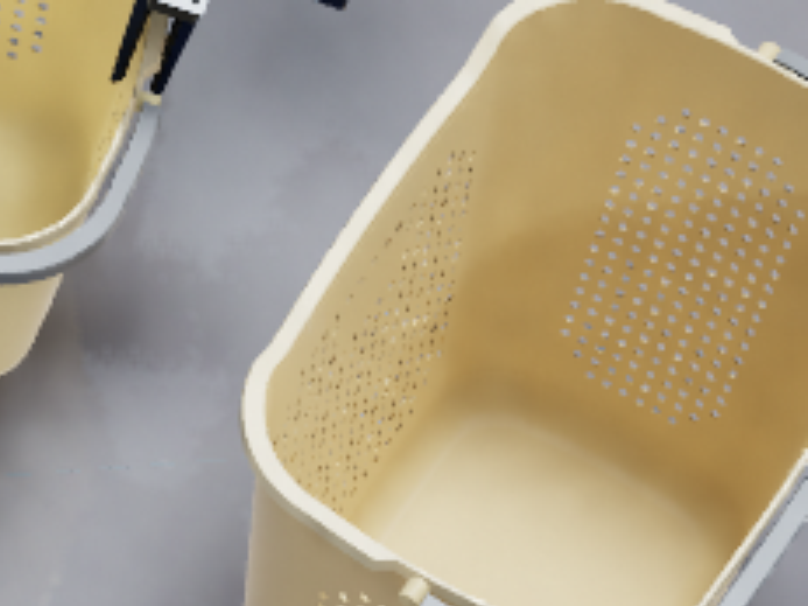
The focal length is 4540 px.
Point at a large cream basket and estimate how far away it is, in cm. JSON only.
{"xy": [585, 579], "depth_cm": 231.0}
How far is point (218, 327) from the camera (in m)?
2.377
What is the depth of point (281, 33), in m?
2.467
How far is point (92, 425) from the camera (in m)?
2.346
